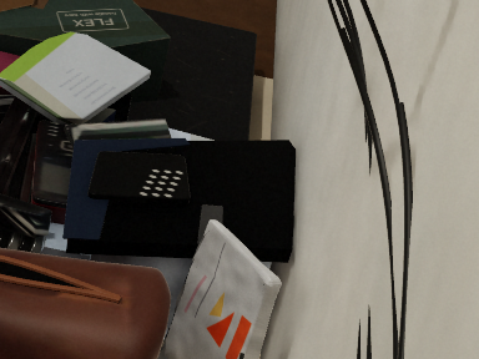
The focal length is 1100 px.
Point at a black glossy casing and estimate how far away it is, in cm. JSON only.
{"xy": [23, 218], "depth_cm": 85.3}
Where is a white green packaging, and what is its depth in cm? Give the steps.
Position in the image: (81, 86)
Opposite edges: (47, 39), (98, 113)
Apparent size = √((98 − 47)² + (113 − 39)²) = 90 px
Physical size ≈ 8.2 cm
Distance = focal length × physical size ÷ apparent size = 1100 × 8.2 ÷ 90 = 100.2 cm
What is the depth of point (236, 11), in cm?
142.4
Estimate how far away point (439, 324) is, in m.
0.441
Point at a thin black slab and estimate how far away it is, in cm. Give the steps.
Position in the image: (126, 181)
Opposite edges: (92, 175), (188, 180)
Apparent size = √((188 − 92)² + (180 − 175)²) = 96 px
Physical size ≈ 7.8 cm
Distance = focal length × physical size ÷ apparent size = 1100 × 7.8 ÷ 96 = 89.4 cm
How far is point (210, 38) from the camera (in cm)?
122.9
